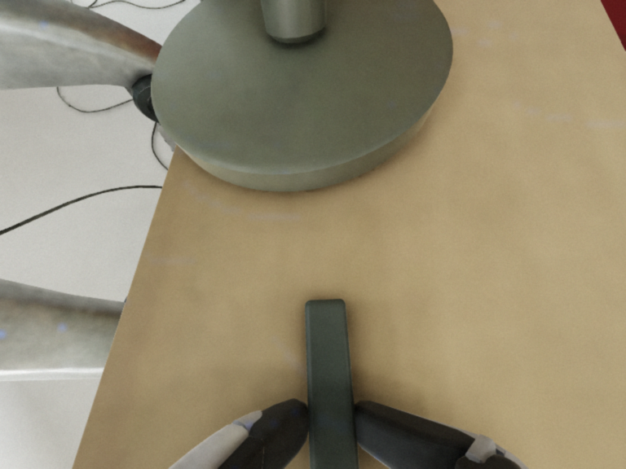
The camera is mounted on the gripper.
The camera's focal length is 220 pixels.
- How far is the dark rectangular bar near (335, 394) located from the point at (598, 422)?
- 0.118 metres.
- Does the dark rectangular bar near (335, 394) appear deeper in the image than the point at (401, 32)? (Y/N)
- N.
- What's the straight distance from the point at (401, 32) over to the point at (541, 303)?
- 0.179 metres.
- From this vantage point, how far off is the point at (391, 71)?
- 0.132 metres.
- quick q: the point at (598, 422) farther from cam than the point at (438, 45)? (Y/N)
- N.
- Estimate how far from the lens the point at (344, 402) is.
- 0.092 metres.
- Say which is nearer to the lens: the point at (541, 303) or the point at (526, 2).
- The point at (541, 303).
